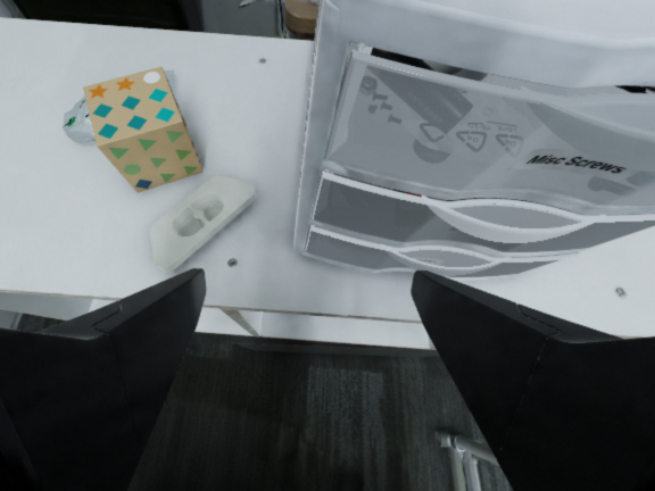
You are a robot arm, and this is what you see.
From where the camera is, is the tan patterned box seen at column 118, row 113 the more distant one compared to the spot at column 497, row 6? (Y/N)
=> Y
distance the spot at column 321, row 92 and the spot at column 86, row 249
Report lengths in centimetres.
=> Roughly 21.9 cm in a straight line.
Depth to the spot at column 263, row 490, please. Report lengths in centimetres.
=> The spot at column 263, row 490 sits about 83.0 cm away.
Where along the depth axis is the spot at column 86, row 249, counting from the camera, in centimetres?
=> Estimated at 19.8 cm.
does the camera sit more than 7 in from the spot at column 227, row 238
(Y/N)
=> Y
